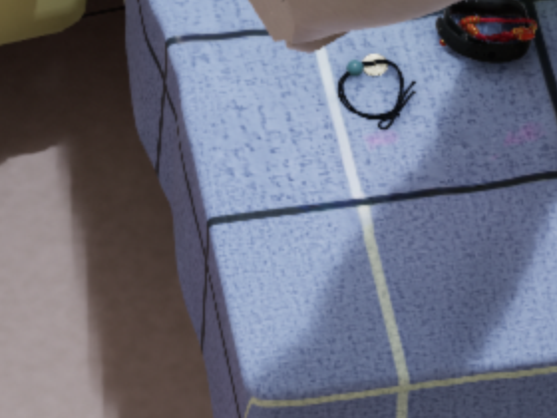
nearer the camera? the spot at pixel (508, 333) or the spot at pixel (158, 257)
Tell me briefly.
the spot at pixel (508, 333)
At what distance from the camera does the black hair tie seen at (378, 66) appear? Tell me briefly.
I'd estimate 3.8 m.
i need the depth for the spot at pixel (478, 285)
Tell me briefly.
3.6 m or so.
Give the 3D distance separating the black hair tie seen at (378, 66) and the spot at pixel (478, 285). Tell me briefly.
Around 0.2 m, point to point.
What's the range from the camera to the spot at pixel (106, 337)? Tell me briefly.
About 4.2 m.
Find the depth of the spot at pixel (140, 124). Tell me briefly.
Depth: 3.9 m.
